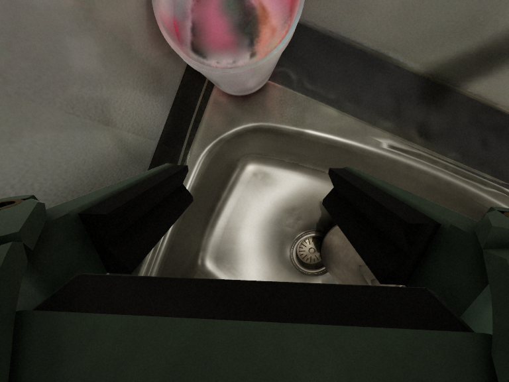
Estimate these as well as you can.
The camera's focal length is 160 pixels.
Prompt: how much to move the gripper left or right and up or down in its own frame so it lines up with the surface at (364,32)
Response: It's 10.8 cm to the right and 11.7 cm up.

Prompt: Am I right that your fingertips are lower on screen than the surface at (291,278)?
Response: No.

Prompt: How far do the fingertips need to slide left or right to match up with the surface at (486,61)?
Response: Close to 20.8 cm to the right.

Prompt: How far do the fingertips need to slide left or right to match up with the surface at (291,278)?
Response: Close to 8.6 cm to the right.

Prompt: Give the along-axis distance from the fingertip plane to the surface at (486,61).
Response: Approximately 9.6 cm.

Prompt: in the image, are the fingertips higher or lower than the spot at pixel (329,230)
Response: In the image, the fingertips appear higher than the spot at pixel (329,230).

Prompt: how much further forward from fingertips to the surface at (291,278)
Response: The surface at (291,278): 20.0 cm.

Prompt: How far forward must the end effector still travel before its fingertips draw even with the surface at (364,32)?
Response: 12.8 cm along the approach axis.

